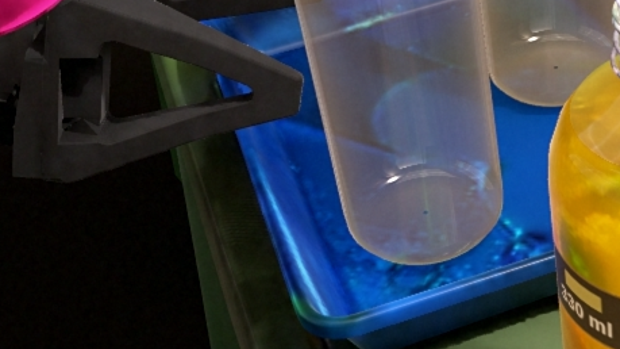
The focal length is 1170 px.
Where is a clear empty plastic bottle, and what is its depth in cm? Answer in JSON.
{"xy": [397, 88], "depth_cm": 38.1}
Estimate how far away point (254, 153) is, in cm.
45.2
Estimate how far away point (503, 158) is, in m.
0.483
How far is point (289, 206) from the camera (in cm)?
44.6
